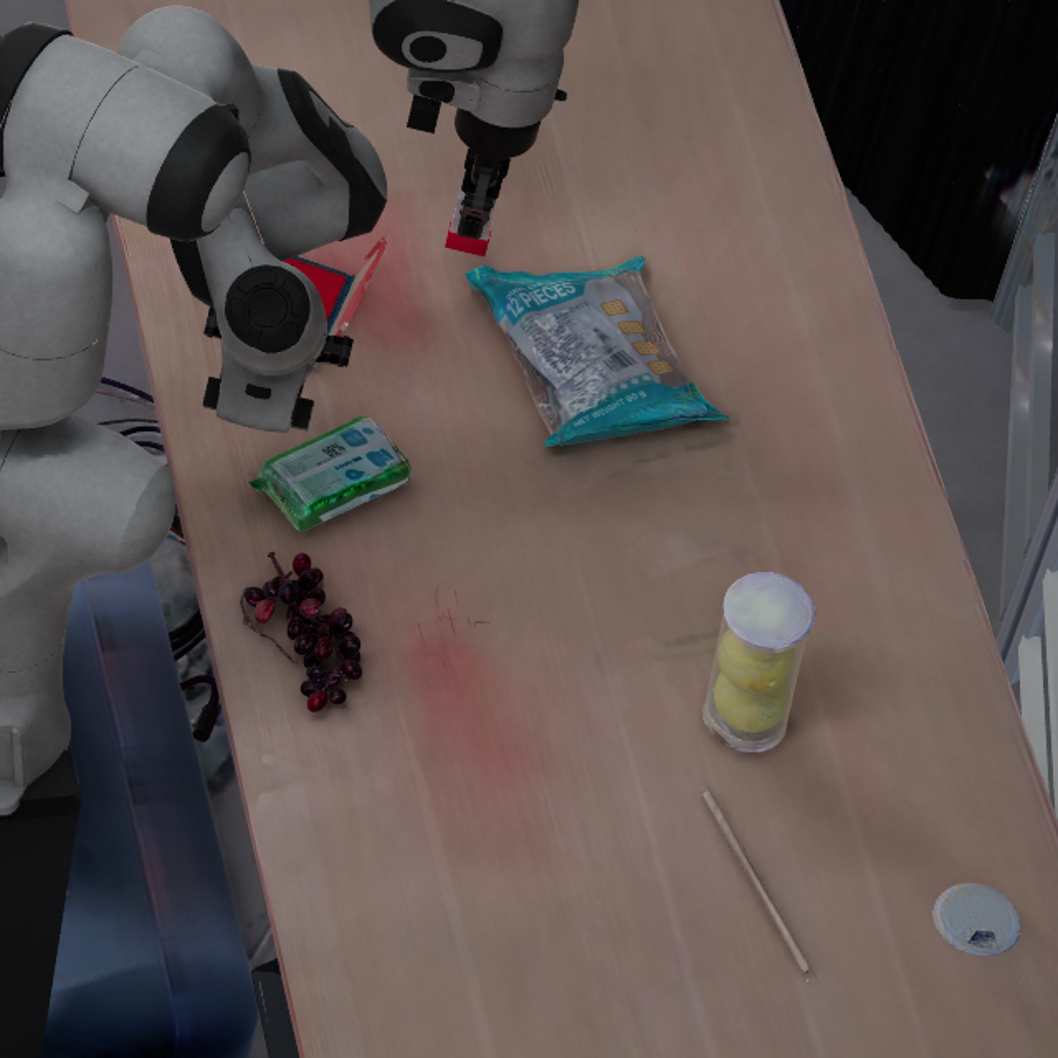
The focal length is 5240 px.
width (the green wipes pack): 7 centimetres
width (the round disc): 8 centimetres
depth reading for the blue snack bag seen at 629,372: 473 centimetres
